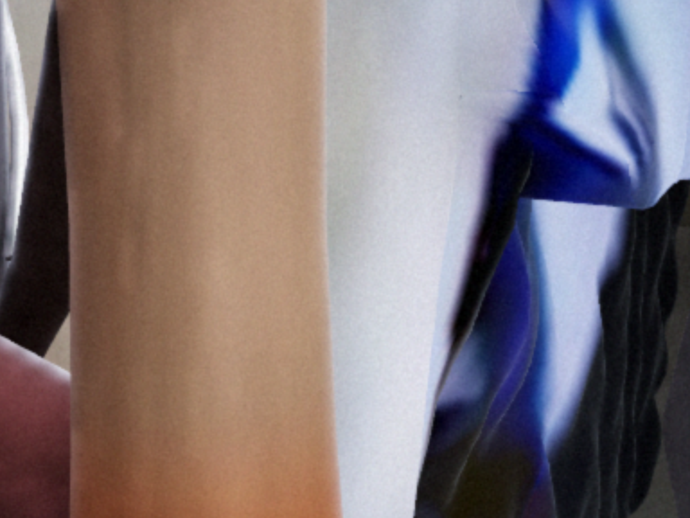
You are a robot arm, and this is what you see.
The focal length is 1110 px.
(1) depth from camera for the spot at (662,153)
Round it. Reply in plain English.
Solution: The depth is 27 inches.
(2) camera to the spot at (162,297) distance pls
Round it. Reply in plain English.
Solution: 5 inches.
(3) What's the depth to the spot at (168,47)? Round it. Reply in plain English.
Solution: The camera is 5 inches from the spot at (168,47).
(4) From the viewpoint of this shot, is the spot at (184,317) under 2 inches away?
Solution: No.
